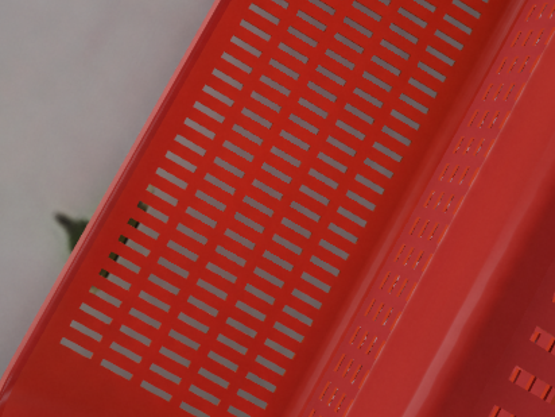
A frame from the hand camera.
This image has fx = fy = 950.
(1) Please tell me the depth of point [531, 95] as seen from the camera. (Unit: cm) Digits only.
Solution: 14.1
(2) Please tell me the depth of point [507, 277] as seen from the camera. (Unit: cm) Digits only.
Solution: 12.8
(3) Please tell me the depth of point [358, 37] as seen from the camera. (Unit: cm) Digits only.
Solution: 37.7
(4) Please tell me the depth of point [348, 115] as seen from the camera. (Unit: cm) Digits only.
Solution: 37.6
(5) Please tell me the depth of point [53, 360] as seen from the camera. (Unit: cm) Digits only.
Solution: 35.9
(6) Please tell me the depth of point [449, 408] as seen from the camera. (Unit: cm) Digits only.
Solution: 12.7
